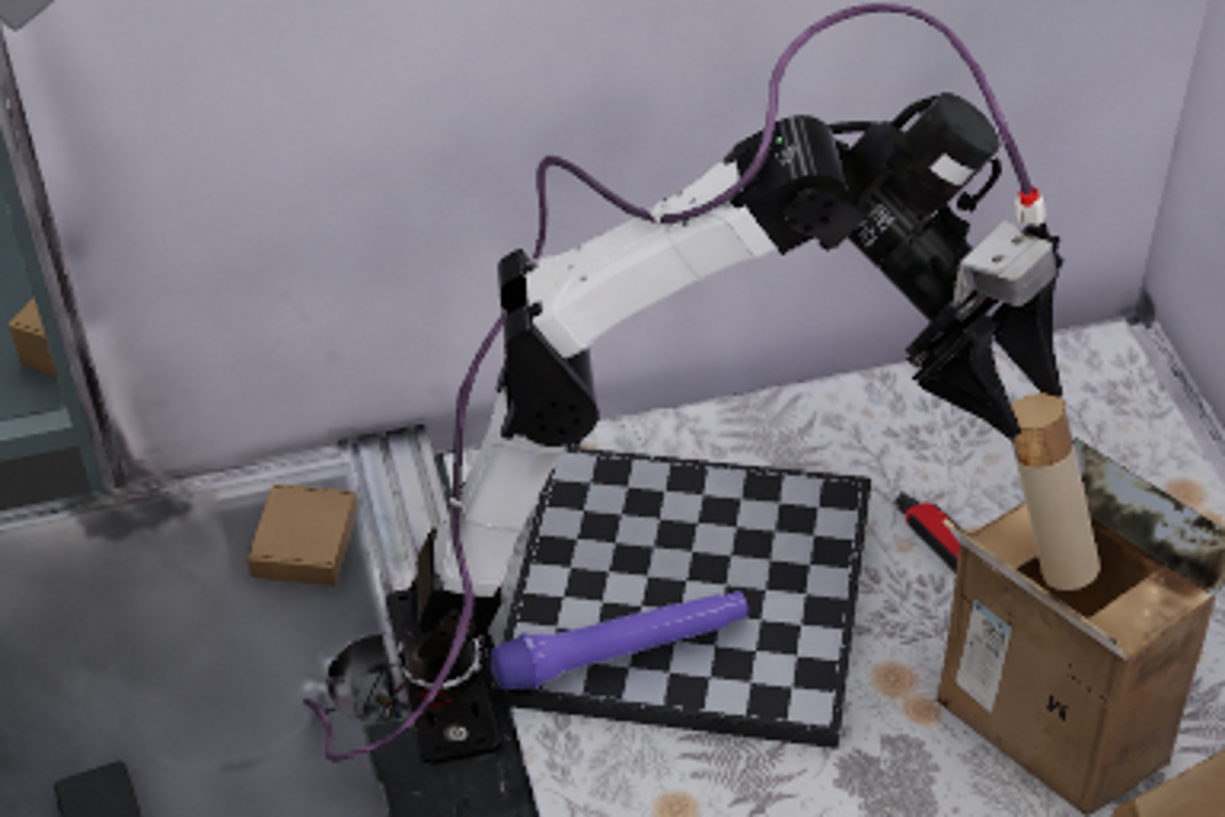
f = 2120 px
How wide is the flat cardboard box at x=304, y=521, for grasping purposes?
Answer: 0.3 feet
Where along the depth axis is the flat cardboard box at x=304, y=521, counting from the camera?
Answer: 6.6 feet
